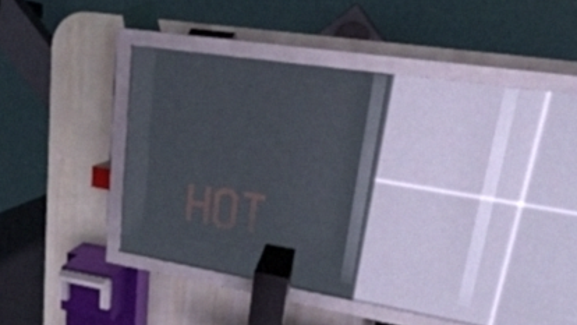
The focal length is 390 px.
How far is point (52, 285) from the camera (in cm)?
28.3
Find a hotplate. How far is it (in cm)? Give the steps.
Position in the image: (551, 233)
Endpoints: (391, 323), (418, 58)
Size in pixels = sqrt((418 - 391)^2 + (323 - 58)^2) = 266 px
Physical size: about 11.6 cm
Distance = focal length * physical size / size in pixels = 390 * 11.6 / 266 = 17.0 cm
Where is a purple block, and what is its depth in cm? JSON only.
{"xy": [121, 295], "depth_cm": 24.6}
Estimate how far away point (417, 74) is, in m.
0.160
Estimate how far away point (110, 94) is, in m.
0.252
